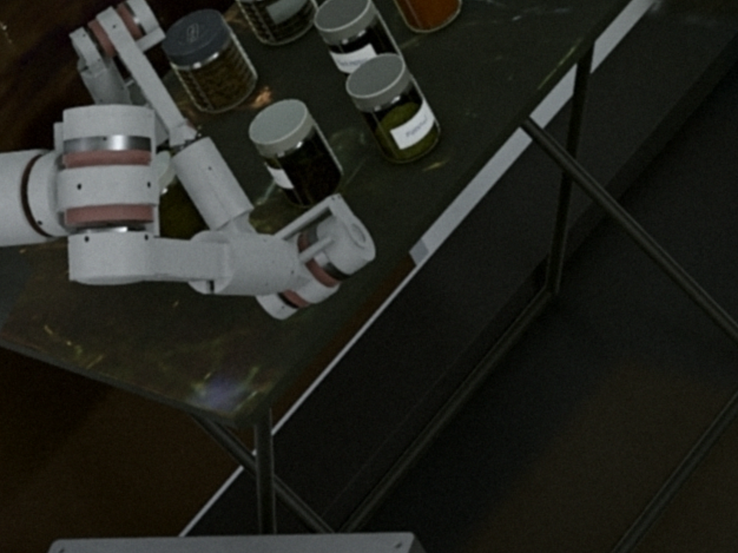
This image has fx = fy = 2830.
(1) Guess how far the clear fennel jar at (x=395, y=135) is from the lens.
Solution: 11.2 feet
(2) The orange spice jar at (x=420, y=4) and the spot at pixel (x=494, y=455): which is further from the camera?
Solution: The spot at pixel (x=494, y=455)
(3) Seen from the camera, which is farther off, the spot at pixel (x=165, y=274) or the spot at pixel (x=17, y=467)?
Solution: The spot at pixel (x=17, y=467)
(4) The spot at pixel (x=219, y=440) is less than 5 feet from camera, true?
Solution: No
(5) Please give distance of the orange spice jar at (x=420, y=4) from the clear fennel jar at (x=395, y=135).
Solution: 0.8 feet
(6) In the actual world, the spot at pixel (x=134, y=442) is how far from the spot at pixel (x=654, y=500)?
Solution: 2.5 feet
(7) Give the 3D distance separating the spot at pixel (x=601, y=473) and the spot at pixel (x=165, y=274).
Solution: 4.4 feet
